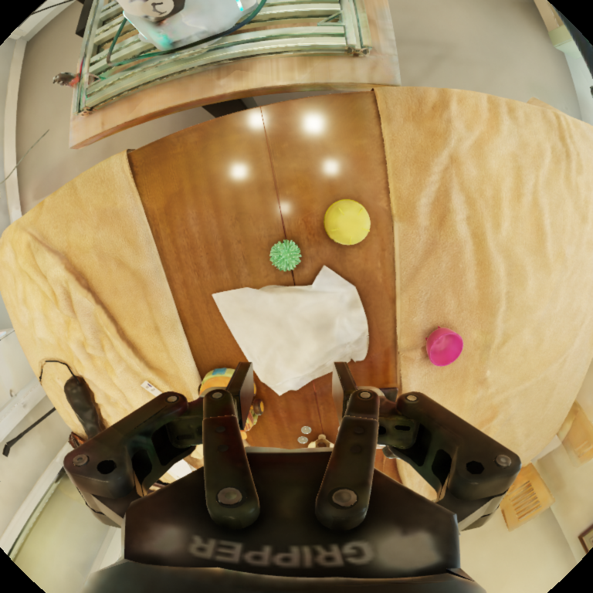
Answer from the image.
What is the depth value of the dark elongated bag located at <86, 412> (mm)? roughly 430 mm
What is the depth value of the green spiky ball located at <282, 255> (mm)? roughly 316 mm
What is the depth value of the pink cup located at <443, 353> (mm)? roughly 378 mm
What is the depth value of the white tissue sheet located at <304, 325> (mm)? roughly 377 mm
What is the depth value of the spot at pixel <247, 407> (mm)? roughly 126 mm
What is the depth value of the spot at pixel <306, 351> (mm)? roughly 392 mm
